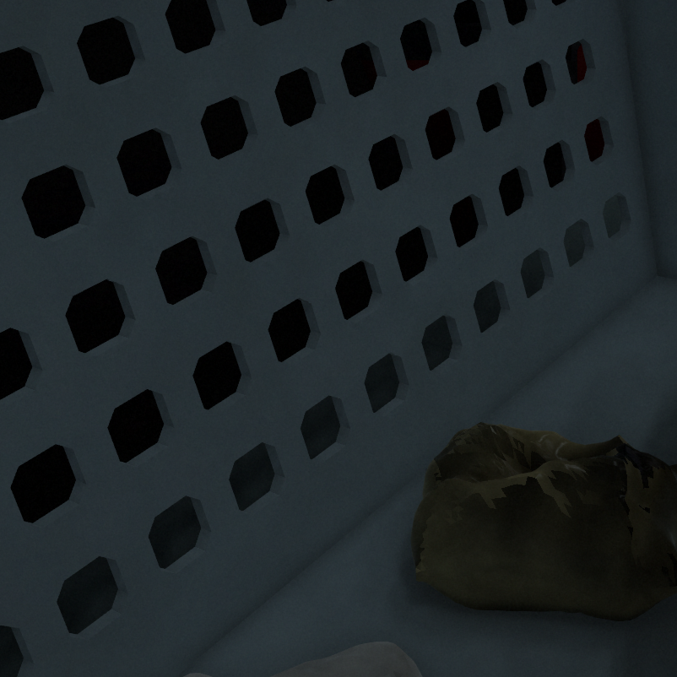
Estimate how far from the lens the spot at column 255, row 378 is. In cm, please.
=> 17.7 cm
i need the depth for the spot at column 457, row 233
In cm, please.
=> 182.3 cm
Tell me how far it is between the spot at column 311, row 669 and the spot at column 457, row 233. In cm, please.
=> 170.5 cm
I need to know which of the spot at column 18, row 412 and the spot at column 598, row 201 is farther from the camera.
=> The spot at column 598, row 201
